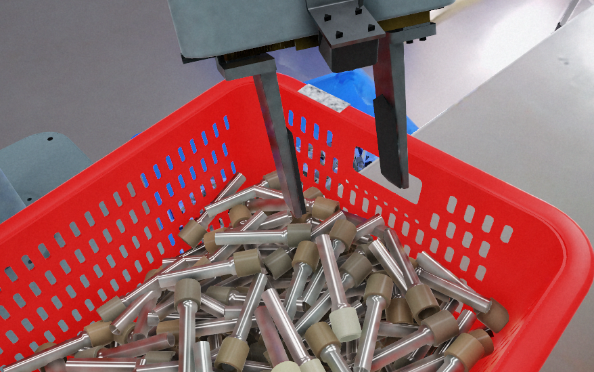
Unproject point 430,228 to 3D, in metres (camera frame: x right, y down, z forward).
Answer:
(0.116, 0.036, 0.484)

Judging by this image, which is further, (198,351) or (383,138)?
(198,351)

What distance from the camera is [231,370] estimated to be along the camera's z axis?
1.386 feet

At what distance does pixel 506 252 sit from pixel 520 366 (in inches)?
5.03

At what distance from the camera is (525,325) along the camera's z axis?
34.8cm

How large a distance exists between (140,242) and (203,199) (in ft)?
0.251

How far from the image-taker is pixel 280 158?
0.318 m

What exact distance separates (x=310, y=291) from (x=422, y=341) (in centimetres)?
9.5

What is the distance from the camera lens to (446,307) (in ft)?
1.529

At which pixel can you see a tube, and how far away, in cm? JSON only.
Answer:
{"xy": [236, 348], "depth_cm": 41.6}

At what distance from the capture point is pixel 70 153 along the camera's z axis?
1204 mm

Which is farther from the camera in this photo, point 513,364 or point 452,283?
point 452,283

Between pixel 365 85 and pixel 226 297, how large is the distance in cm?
112.1

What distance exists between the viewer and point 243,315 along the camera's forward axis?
0.442 meters

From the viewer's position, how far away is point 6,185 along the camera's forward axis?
0.960 meters

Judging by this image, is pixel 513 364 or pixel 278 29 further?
pixel 513 364

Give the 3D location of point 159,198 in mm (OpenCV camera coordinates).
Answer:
(-303, 28, 1230)

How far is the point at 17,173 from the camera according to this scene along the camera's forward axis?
1.169 meters
